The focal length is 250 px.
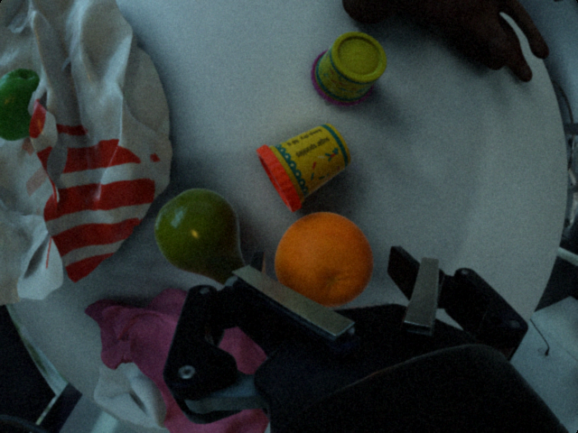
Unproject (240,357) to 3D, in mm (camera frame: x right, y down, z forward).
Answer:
(-40, 116, 178)

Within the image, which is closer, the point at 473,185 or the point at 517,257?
the point at 473,185

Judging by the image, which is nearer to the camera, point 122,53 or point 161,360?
point 122,53

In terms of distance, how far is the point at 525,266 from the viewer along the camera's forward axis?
240 millimetres

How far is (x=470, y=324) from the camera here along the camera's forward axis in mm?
95

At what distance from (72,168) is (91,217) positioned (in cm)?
4.4

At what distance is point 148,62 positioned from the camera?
6.34 inches

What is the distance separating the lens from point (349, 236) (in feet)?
0.534

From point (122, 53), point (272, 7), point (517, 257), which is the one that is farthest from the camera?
point (517, 257)

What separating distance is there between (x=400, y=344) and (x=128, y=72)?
0.243m

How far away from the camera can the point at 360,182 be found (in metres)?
0.205

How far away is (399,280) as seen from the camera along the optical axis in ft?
0.472

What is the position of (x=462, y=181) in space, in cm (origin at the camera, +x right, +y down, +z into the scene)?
(17.6, -3.5, 20.7)

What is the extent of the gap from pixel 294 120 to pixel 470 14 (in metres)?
0.191

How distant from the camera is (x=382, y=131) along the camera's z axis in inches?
7.65

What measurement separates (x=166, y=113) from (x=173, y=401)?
25.3cm

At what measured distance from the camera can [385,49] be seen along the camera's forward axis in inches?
6.88
